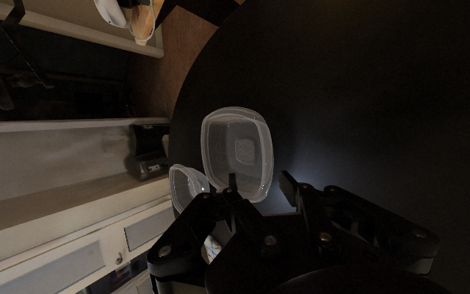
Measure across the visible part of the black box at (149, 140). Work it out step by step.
True size ≈ 38.6 cm
Endpoints: (149, 124), (149, 153)
Apparent size = 153 − 124 = 29 px
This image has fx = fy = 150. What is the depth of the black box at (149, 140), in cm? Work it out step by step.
Distance from the camera = focal length × true size / apparent size = 150 × 38.6 / 29 = 199.7 cm
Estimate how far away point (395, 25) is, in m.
0.157
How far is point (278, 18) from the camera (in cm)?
23.4
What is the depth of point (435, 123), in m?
0.151
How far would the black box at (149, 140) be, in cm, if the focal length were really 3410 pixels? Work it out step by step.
Distance from the camera = focal length × true size / apparent size = 3410 × 38.6 / 29 = 4538.8 cm
